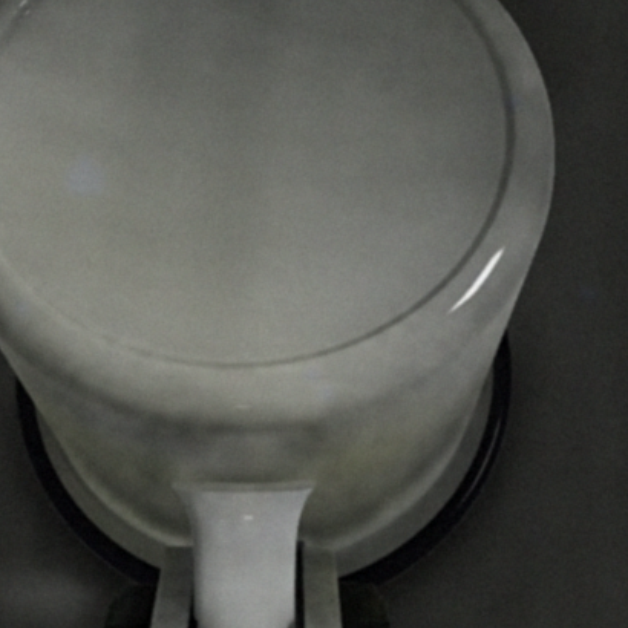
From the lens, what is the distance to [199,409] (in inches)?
5.00

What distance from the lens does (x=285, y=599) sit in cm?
14.7

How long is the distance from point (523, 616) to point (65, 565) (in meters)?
0.084

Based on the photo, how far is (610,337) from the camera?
0.230 metres

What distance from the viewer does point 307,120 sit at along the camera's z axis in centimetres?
14.2

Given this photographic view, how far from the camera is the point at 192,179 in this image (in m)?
0.138

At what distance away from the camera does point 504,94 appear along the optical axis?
0.470ft

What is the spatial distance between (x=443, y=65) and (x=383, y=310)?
35mm

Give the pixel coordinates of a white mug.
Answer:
(178,181)

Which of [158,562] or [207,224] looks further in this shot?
[158,562]

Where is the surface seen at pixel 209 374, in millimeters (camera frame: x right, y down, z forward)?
(-12, 7, 127)

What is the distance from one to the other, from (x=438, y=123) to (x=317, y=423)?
0.134ft

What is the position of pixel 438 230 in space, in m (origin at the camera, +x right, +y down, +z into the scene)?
(0.015, -0.010, 0.136)

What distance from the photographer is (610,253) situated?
0.238 m

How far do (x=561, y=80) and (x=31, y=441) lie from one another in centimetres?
14.0

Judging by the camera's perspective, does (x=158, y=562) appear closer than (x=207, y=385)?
No

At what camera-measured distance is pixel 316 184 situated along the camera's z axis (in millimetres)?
138
